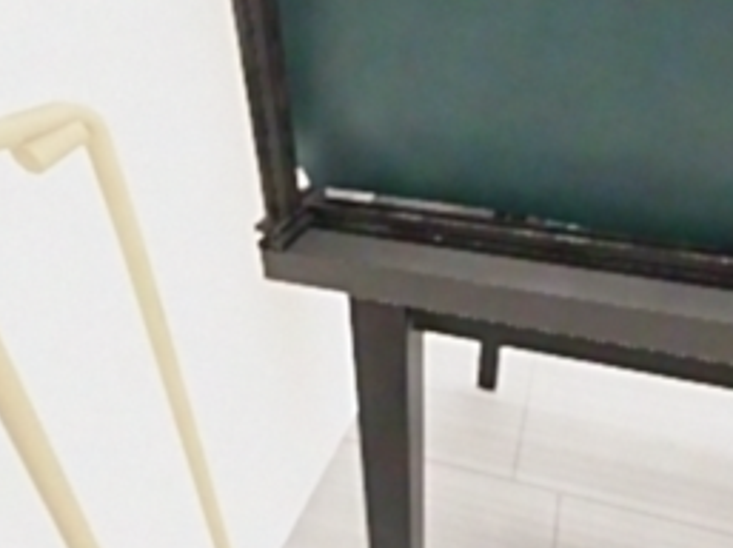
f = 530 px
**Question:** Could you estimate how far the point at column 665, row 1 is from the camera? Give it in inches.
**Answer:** 9.1

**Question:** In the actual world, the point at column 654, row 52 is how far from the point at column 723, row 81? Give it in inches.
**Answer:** 1.5

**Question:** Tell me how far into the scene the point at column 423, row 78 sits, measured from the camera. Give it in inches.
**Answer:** 11.9

